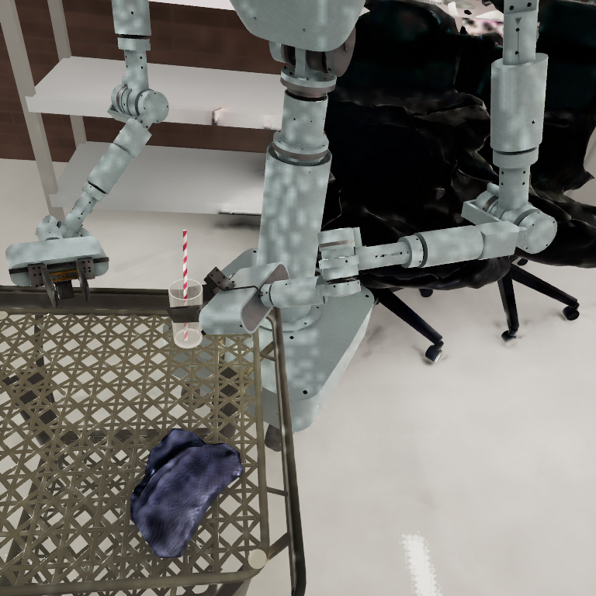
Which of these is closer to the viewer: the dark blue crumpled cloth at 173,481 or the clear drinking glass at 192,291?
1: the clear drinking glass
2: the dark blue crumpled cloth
2
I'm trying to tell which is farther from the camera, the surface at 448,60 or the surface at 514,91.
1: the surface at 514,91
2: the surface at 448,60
2
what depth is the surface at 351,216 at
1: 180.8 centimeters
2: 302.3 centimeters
1
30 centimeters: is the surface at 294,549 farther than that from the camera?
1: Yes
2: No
1
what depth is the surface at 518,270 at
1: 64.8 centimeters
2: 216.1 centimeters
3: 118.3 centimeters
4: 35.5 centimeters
2
